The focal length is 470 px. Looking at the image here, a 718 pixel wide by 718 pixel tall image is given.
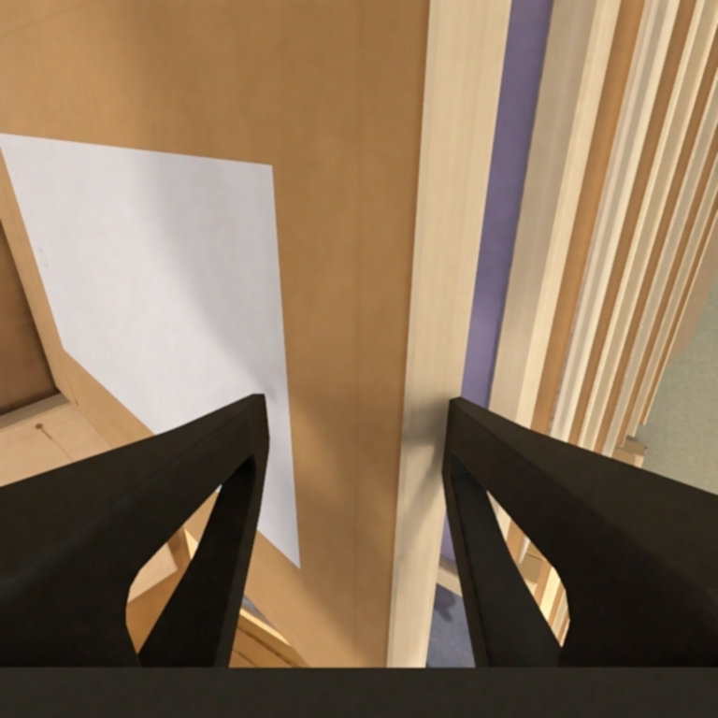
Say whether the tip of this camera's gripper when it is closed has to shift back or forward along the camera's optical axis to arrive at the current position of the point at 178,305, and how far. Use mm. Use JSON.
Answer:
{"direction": "forward", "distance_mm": 32}

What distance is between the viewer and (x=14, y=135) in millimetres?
199

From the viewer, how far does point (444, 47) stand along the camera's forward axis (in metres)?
0.06

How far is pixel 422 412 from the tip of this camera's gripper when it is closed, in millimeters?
23

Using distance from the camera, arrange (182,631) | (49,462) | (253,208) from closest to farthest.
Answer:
(182,631) < (253,208) < (49,462)

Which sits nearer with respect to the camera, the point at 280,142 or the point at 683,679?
the point at 683,679

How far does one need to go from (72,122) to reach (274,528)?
0.475ft

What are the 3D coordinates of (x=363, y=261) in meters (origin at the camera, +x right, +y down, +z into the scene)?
(0.001, -0.017, 0.080)

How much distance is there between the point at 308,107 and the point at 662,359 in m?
0.27

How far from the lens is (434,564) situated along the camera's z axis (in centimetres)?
12.1

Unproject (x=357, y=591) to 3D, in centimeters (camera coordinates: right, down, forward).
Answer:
(0.0, 6.0, 12.0)

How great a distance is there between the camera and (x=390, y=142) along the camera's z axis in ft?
0.23

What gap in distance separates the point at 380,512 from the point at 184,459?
5.4 cm

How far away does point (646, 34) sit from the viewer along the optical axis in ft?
0.38

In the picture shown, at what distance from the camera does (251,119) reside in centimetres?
8.9

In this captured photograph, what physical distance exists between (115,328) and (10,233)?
14.1 cm

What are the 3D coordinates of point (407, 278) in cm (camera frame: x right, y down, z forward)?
(0.8, -1.3, 7.5)

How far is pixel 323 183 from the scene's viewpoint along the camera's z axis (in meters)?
0.08

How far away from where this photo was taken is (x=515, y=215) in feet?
0.41

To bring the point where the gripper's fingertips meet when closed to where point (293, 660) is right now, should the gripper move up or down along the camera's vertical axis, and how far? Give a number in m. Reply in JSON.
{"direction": "down", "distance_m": 0.303}

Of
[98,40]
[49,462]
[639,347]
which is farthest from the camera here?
[49,462]

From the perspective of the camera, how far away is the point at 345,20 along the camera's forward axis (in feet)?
0.22

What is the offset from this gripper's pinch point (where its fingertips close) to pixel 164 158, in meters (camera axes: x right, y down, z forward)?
(-0.047, -0.063, 0.009)

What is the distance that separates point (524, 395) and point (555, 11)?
9.3 cm

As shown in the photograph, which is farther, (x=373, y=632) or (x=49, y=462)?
(x=49, y=462)

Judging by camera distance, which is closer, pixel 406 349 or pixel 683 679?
pixel 683 679
